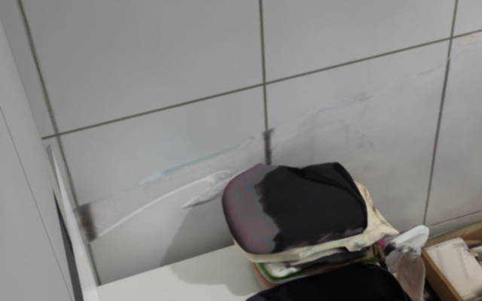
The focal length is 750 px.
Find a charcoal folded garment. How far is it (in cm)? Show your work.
Location: (332, 197)
Edge pixels: (225, 217), (358, 189)
Size in the image = sqrt((358 - 225)^2 + (217 - 189)^2) = 136 px
Actual size: about 23.0 cm
Depth = focal length * actual size / size in the image = 750 * 23.0 / 136 = 126.8 cm
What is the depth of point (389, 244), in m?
1.36
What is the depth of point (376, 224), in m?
1.24
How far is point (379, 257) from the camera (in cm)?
127.7
